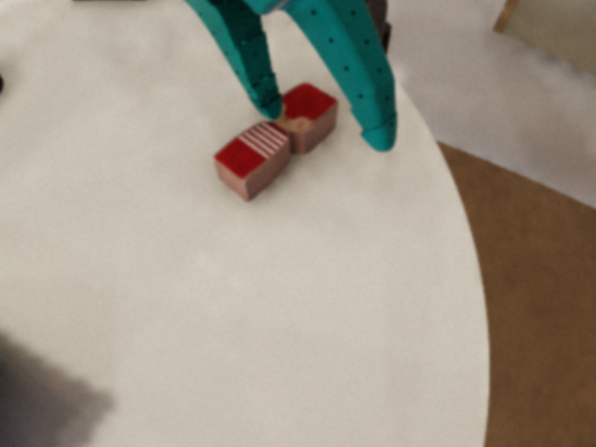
How distant is the red striped block at x=263, y=166 from pixel x=516, y=213 (millimeters)? Format: JSON
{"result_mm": 1075}
In this picture, how far from the camera is the red striped block at x=263, y=166 (millimeters)? Format: JSON
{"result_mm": 186}
Need depth of pixel x=28, y=278 from the camera. (in millimeters) Format: JSON
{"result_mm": 178}
what depth is pixel x=316, y=339 at
(in millimeters) Format: JSON
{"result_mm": 166}
Depth to pixel x=535, y=206, please. (in millimeters) Format: JSON
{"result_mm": 1044}
